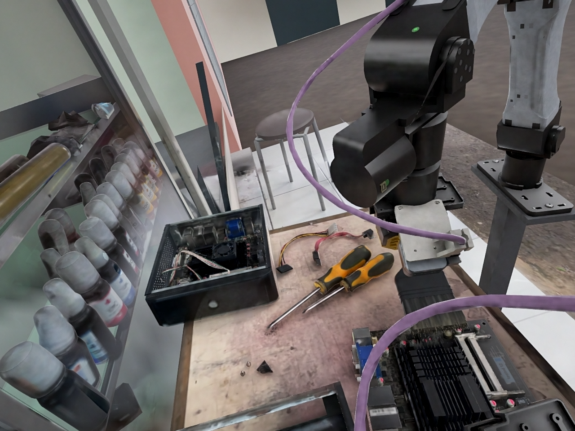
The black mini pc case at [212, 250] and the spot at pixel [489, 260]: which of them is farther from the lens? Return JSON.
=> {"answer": "spot at pixel [489, 260]"}
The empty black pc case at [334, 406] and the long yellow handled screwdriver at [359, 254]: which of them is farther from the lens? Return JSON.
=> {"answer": "long yellow handled screwdriver"}
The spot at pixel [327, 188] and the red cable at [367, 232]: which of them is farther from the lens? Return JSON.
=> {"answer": "spot at pixel [327, 188]"}
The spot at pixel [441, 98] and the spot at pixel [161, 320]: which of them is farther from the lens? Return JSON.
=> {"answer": "spot at pixel [161, 320]"}
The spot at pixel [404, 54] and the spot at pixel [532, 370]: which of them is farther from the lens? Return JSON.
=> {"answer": "spot at pixel [532, 370]"}
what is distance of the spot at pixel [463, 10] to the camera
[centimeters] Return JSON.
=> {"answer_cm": 26.4}
